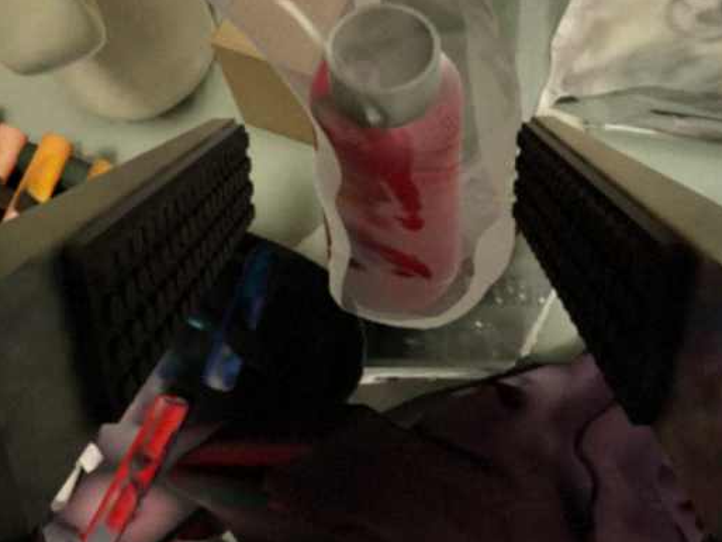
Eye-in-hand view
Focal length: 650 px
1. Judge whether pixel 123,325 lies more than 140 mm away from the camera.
no
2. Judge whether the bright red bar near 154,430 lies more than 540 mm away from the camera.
no
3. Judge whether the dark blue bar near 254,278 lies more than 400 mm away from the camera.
no
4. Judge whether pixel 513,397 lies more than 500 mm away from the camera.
no
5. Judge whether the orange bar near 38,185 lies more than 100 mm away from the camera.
yes
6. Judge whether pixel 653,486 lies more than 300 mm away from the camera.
no
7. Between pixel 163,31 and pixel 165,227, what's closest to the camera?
pixel 165,227
